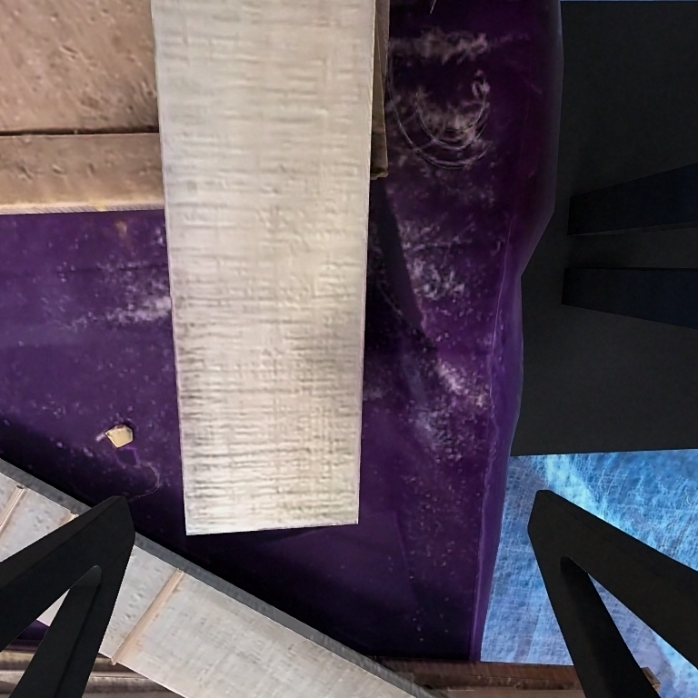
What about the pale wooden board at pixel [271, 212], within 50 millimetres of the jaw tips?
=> Nope
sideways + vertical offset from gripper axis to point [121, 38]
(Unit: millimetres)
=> Left 72 millimetres, up 118 millimetres
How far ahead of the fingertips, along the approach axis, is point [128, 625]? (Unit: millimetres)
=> Approx. 83 millimetres
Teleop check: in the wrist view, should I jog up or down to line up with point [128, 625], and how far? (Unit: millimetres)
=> Down 167 millimetres
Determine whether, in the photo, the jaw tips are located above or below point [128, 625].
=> Above
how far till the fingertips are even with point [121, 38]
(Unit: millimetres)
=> Approx. 102 millimetres
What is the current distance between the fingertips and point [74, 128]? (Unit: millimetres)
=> Approx. 161 millimetres
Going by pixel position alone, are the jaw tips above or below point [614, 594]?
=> Above
